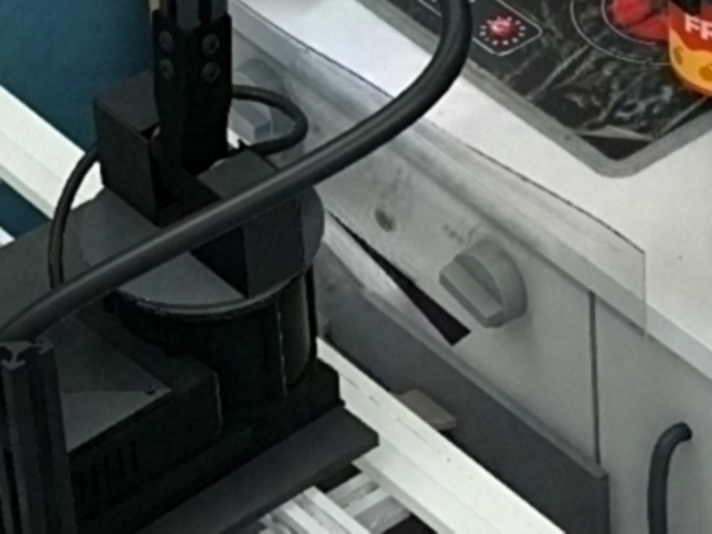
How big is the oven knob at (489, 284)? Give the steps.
True size ≈ 4.3 cm
Edges: (457, 252), (522, 316)
Apparent size = √((522 − 457)² + (316 − 252)²) = 91 px
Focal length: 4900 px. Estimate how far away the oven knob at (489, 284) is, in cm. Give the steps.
Depth = focal length × true size ÷ apparent size = 4900 × 4.3 ÷ 91 = 231.5 cm
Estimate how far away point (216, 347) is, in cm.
210.3
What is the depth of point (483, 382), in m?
2.371
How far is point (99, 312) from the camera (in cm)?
212.9
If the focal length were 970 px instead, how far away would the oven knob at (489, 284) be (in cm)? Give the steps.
Depth = focal length × true size ÷ apparent size = 970 × 4.3 ÷ 91 = 45.8 cm
